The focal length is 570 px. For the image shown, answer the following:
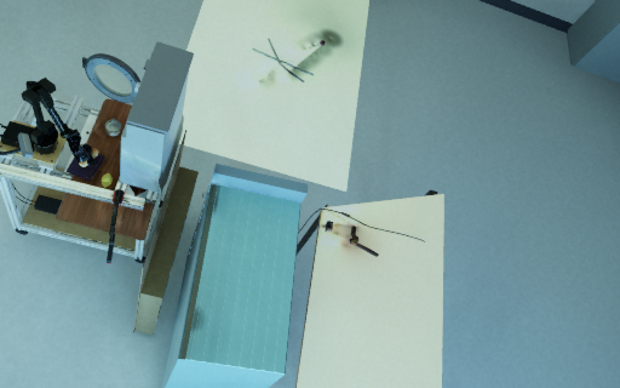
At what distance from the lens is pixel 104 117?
8.063 ft

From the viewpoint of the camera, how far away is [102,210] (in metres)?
2.257

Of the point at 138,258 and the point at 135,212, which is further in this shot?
the point at 138,258

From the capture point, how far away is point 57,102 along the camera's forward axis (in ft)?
8.017

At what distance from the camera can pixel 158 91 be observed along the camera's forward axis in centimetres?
201.6

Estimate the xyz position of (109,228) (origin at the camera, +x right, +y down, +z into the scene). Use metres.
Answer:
(-0.789, 0.136, 2.231)

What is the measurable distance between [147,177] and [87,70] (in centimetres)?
51.2

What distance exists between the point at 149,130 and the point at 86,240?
111.8 centimetres

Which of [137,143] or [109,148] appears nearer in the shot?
[137,143]

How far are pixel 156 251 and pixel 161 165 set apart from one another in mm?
447

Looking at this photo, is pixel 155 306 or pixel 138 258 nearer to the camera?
pixel 155 306

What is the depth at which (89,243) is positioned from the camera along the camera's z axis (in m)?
2.803

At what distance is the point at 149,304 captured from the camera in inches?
94.79

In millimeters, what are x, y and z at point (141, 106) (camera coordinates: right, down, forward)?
(-586, -305, 1967)

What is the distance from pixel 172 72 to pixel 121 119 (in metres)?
0.527

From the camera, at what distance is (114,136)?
2427 mm

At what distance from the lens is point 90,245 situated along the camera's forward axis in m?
2.822
